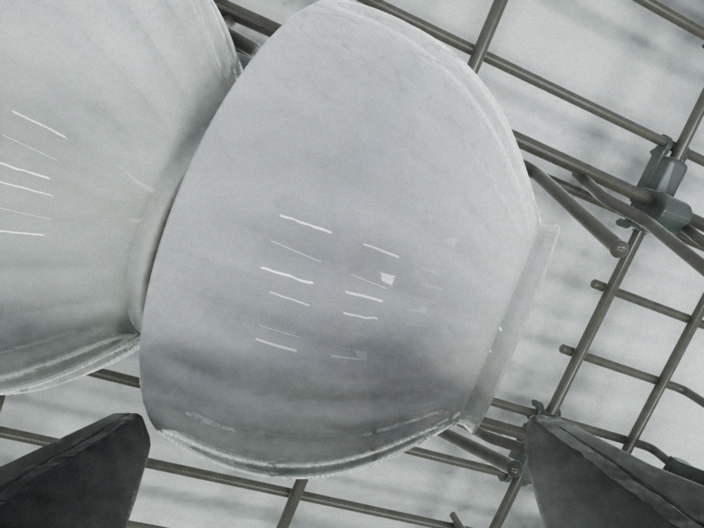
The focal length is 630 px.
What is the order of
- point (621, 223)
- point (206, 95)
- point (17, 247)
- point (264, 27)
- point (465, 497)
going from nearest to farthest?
1. point (17, 247)
2. point (206, 95)
3. point (264, 27)
4. point (621, 223)
5. point (465, 497)

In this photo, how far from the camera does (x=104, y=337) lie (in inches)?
5.02

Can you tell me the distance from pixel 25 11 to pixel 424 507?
264 millimetres

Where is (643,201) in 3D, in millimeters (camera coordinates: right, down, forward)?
(107, -23, 229)

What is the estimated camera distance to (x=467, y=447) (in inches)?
6.81

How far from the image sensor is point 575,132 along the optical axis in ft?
0.86

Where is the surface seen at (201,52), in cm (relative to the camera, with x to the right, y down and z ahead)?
(-3.0, -4.3, 12.7)

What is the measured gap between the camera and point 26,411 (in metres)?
0.24

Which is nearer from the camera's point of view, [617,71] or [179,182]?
[179,182]

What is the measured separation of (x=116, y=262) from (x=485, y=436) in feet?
0.50

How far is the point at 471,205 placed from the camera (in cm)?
12.0

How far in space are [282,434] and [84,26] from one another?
0.08 meters

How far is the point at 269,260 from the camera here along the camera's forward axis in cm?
10.7

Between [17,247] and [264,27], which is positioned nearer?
[17,247]

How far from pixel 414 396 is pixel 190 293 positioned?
1.89 inches

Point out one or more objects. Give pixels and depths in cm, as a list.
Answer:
- grey wire dish rack (662,174): 23.2 cm
- white bowl (306,243): 10.8 cm

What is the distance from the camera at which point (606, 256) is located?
283mm

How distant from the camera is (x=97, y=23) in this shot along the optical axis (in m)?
0.11
